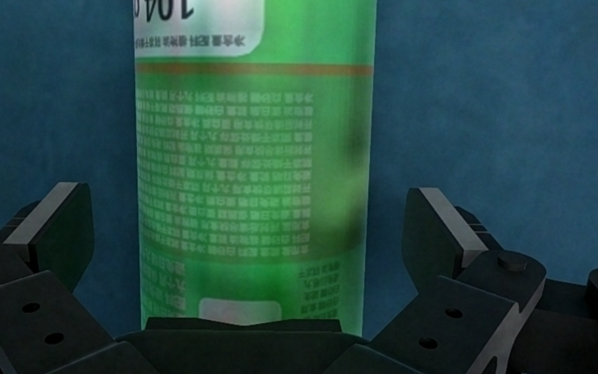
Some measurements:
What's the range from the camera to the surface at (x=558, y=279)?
Around 0.209m
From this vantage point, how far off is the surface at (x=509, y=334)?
Around 0.090m
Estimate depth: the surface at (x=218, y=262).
Around 0.131m
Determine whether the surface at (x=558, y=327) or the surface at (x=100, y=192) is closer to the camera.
The surface at (x=558, y=327)
